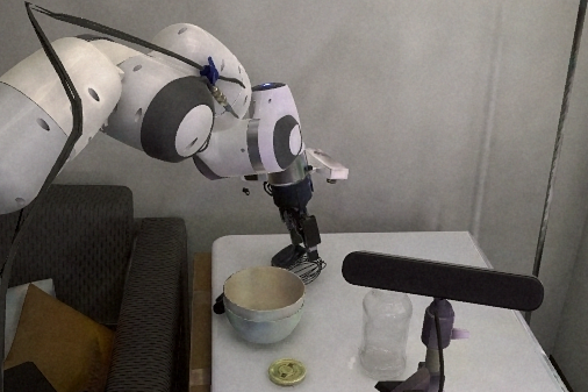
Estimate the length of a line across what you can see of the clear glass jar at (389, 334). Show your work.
Physical size ≈ 7.9 cm
Opposite edges: (361, 332), (407, 336)
Apparent size = √((407 - 361)² + (336 - 332)²) = 46 px
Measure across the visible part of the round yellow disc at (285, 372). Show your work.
Physical size ≈ 6.5 cm
Opposite edges: (268, 372), (306, 372)
Apparent size = 306 - 268 = 38 px
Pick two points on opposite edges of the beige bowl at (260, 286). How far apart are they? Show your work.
Physical size ≈ 14.8 cm
Opposite edges: (223, 293), (305, 293)
Apparent size = 305 - 223 = 82 px
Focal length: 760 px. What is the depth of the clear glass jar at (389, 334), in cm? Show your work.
Depth = focal length · physical size / apparent size = 760 · 7.9 / 46 = 130.5 cm
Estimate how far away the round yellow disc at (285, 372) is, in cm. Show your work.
Depth = focal length · physical size / apparent size = 760 · 6.5 / 38 = 130.0 cm
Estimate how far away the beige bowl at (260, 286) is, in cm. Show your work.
Depth = focal length · physical size / apparent size = 760 · 14.8 / 82 = 137.2 cm
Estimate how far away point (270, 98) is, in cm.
131.2
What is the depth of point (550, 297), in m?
2.212
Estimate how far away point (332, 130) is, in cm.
186.6
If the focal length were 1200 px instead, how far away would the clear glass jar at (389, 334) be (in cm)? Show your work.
Depth = focal length · physical size / apparent size = 1200 · 7.9 / 46 = 206.1 cm
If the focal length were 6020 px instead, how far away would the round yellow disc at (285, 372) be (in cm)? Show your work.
Depth = focal length · physical size / apparent size = 6020 · 6.5 / 38 = 1029.7 cm
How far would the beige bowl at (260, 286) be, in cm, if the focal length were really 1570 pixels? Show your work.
Depth = focal length · physical size / apparent size = 1570 · 14.8 / 82 = 283.4 cm
